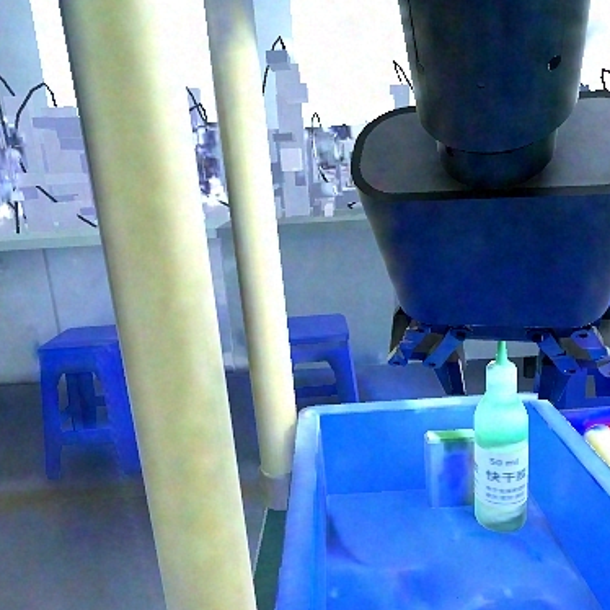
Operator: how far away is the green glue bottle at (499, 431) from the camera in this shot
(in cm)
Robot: 35.2 centimeters
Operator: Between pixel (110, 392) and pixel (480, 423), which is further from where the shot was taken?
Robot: pixel (110, 392)
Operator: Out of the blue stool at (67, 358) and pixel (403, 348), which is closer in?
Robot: pixel (403, 348)
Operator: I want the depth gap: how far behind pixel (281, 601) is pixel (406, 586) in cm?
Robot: 9.4 centimeters
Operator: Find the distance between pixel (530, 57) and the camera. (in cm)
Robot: 12.6 centimeters
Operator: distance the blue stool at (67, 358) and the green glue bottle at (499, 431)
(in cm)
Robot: 183.7 centimeters
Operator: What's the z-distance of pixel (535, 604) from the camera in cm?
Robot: 31.0 centimeters
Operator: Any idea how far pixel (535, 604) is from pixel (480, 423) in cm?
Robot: 10.6 centimeters
